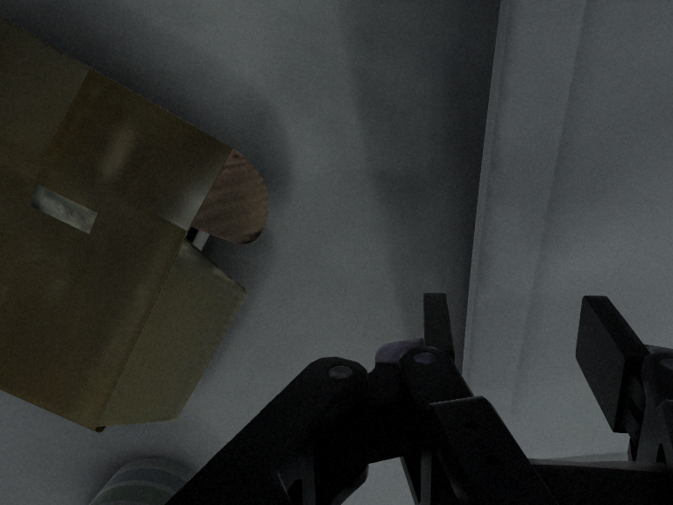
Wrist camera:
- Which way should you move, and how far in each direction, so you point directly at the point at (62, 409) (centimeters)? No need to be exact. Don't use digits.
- left by nineteen centimetres; down by eight centimetres
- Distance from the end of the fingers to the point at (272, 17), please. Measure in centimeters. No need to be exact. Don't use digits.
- eighteen centimetres
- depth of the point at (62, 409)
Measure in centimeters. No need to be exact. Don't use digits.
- twenty-six centimetres
